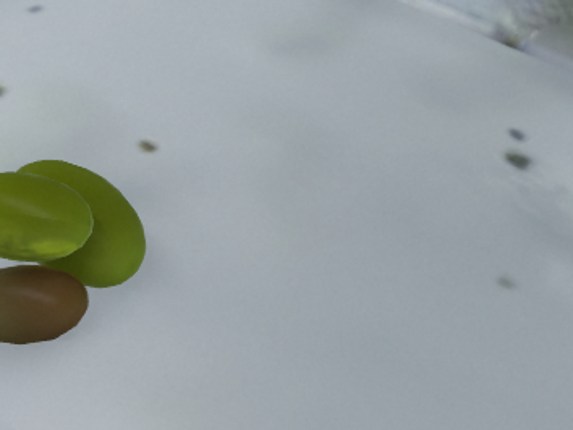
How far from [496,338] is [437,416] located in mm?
23

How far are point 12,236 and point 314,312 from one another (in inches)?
2.25

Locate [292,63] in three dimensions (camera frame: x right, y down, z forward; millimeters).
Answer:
(1, -38, 250)

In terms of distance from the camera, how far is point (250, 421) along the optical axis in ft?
0.544

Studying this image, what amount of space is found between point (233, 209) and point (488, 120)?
0.230 ft

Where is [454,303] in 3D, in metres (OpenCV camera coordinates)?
(0.032, 0.017, 0.191)

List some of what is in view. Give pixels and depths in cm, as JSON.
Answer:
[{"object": "loose grape", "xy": [52, 214], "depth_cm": 16.3}, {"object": "stray grape", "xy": [46, 298], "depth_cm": 17.0}]

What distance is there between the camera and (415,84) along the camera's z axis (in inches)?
9.73

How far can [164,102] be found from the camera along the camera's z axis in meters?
0.232

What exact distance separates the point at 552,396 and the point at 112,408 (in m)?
0.076

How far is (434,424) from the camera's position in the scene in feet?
0.554

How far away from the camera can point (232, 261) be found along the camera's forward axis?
19.4 cm

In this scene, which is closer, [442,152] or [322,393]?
[322,393]

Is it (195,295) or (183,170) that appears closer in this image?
(195,295)

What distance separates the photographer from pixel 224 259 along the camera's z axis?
19.4 cm

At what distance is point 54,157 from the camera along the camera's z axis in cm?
21.3

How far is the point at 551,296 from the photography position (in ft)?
0.639

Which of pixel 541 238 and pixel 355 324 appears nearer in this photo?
pixel 355 324
